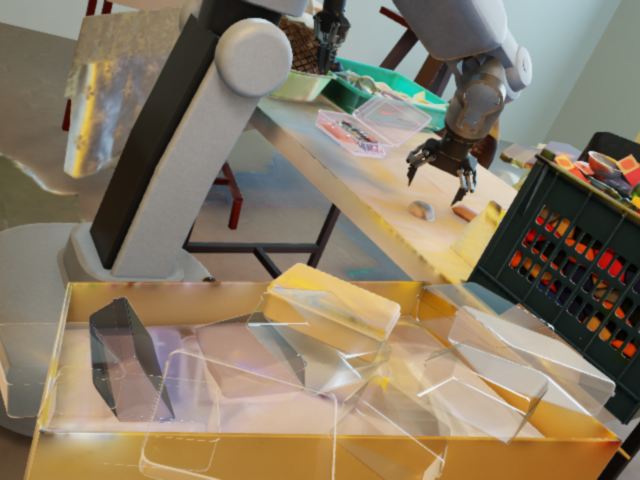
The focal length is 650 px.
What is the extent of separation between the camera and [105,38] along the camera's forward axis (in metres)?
1.953

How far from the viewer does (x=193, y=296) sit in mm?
813

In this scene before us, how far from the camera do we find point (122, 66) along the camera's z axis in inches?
79.69

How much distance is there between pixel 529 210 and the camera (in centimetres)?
90.9

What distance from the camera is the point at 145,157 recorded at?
1259mm

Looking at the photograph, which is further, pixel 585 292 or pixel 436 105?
pixel 436 105

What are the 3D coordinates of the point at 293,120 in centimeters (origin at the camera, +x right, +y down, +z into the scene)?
(-5.8, -26.2, 141.9)

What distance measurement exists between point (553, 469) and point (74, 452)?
0.504 meters

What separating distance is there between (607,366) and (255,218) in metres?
1.911

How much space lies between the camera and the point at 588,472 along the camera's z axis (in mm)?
737

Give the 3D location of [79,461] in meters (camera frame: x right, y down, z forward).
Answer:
(-0.205, 0.189, 0.553)

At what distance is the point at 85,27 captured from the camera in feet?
6.255

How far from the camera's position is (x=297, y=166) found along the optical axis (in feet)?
4.249

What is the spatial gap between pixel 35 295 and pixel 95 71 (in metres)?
0.943

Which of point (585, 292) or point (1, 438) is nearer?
point (585, 292)

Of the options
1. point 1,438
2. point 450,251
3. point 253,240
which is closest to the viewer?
point 450,251

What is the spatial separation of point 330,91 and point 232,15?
0.522m
